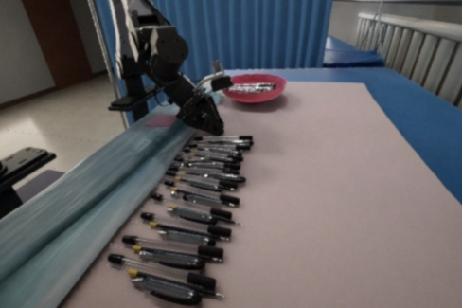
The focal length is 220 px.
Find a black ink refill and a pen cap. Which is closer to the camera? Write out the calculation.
Black ink refill: pixel (151, 249), depth ≈ 25.2 cm
Pen cap: pixel (178, 298), depth ≈ 20.1 cm
Comparison: 20.1 < 25.2
Answer: pen cap
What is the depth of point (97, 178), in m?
0.322
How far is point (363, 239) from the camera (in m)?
0.246
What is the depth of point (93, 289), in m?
0.225
